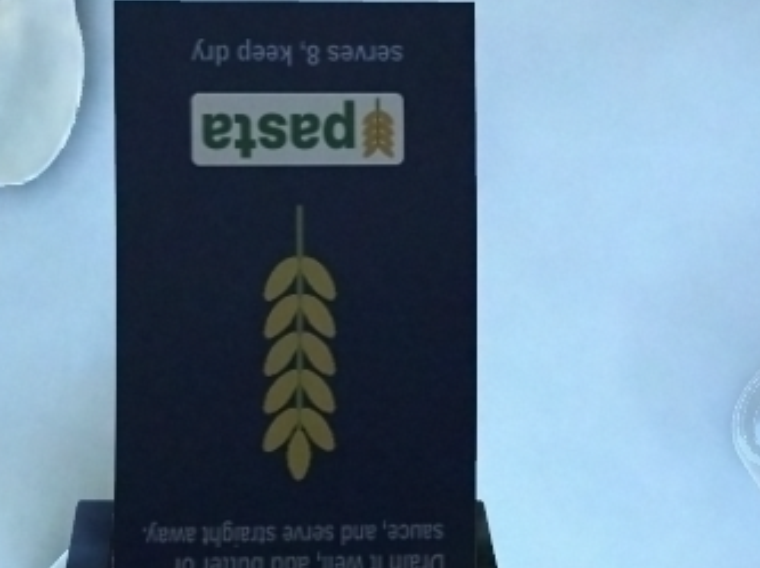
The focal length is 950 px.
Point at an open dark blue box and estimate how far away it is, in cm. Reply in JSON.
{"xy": [357, 395], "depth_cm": 11.2}
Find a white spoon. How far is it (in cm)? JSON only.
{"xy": [39, 58], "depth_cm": 27.1}
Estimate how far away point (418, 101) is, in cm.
11.3
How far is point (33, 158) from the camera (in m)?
0.275
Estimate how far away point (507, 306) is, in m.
0.325
